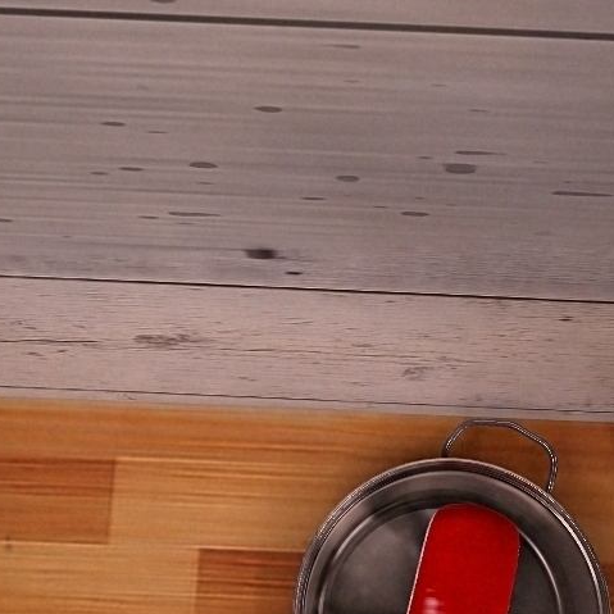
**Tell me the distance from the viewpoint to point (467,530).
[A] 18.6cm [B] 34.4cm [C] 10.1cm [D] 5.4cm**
B

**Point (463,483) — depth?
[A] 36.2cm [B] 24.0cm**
A

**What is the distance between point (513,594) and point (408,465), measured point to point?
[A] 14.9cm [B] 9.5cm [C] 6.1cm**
C

